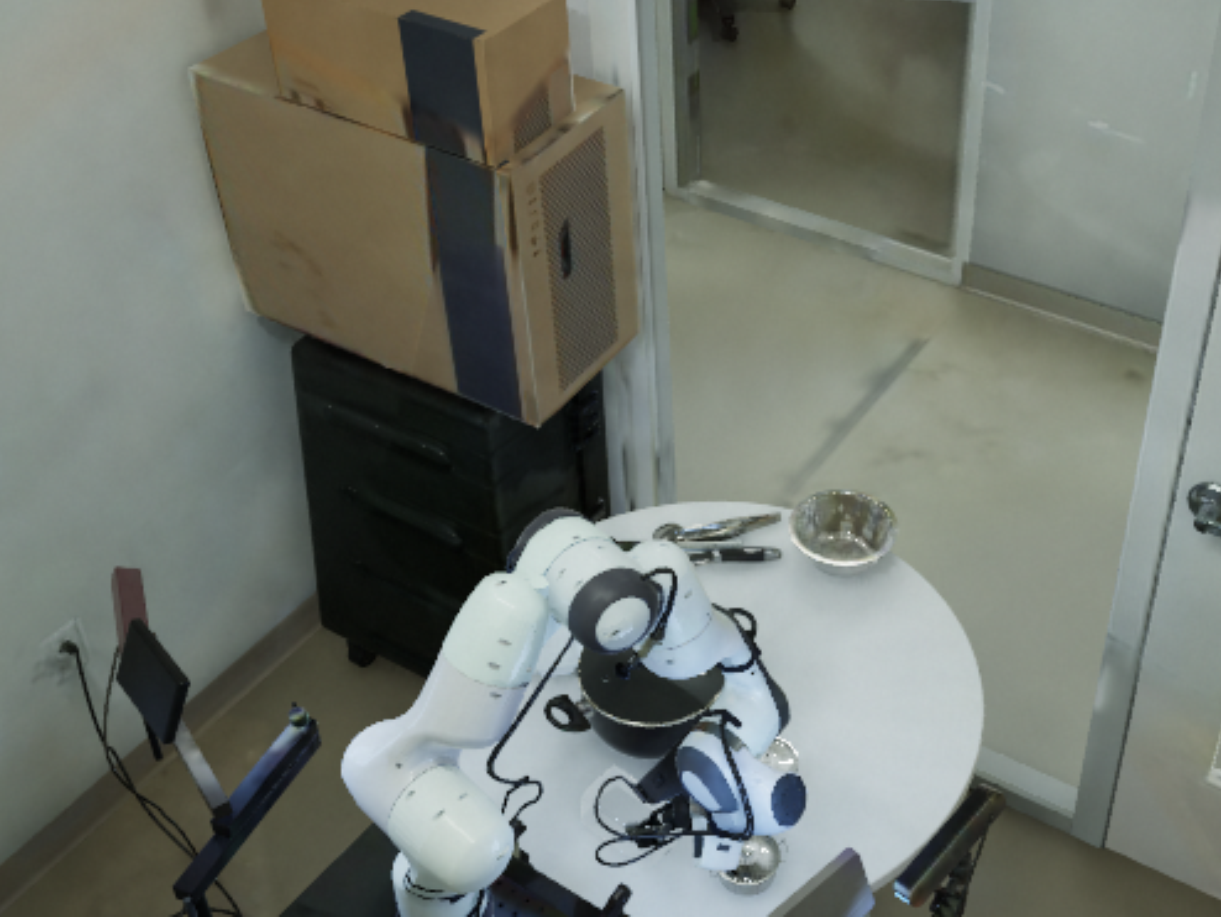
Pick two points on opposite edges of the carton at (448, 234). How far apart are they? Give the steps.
Physical size ≈ 80.3 cm
Edge pixels: (220, 202), (635, 262)
Size in pixels = √((635 - 220)² + (262 - 202)²) = 419 px
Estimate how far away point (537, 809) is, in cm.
242.4
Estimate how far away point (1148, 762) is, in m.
3.020
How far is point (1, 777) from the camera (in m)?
2.999
